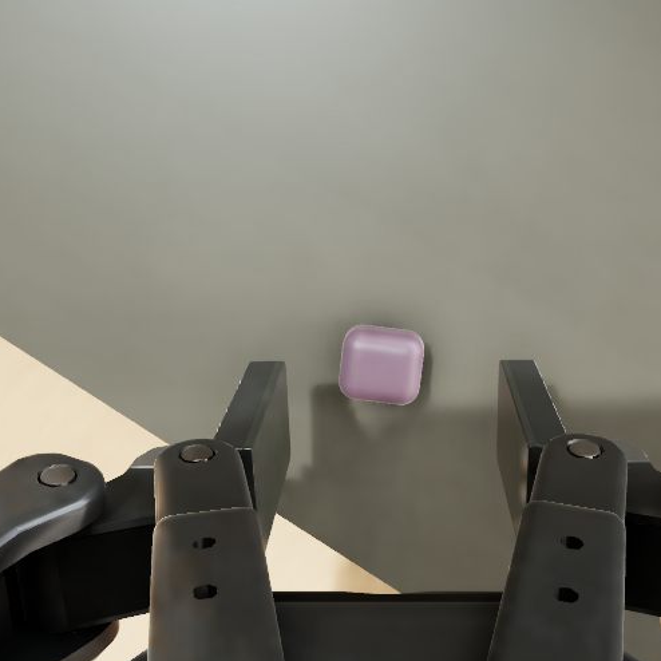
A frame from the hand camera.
Looking through the camera, the pink rounded block is about 0.183 metres away.
The real width of the pink rounded block is roughly 0.018 metres.
